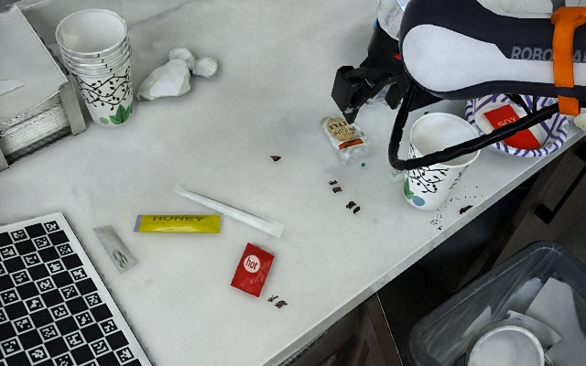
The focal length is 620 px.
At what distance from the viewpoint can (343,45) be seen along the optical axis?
40.43 inches

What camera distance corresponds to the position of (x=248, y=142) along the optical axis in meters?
0.892

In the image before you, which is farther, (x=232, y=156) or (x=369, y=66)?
(x=232, y=156)

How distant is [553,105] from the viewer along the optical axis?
483 mm

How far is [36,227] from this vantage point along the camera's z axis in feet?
2.520

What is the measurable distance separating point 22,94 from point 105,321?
0.298 meters

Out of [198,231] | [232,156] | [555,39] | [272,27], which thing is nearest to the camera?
[555,39]

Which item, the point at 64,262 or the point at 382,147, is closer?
the point at 64,262

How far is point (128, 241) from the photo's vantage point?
78.5cm

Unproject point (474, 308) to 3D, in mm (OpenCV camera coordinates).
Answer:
(343, 238, 1177)

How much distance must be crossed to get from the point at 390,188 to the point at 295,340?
0.850ft

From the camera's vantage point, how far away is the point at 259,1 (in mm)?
1082

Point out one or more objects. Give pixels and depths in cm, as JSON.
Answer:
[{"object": "stacked paper cup", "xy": [108, 34], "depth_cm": 83.9}, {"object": "nut spread packet", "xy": [353, 142], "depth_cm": 89.4}, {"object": "yellow packet", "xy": [184, 220], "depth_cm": 79.6}]

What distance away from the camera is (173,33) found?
1.020 metres

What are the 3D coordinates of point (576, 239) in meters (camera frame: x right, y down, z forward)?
(0.849, 0.169, 1.867)

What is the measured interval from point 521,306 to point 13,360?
103.3 centimetres

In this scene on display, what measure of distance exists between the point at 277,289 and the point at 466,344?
2.357 feet

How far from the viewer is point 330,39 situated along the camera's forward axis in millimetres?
1033
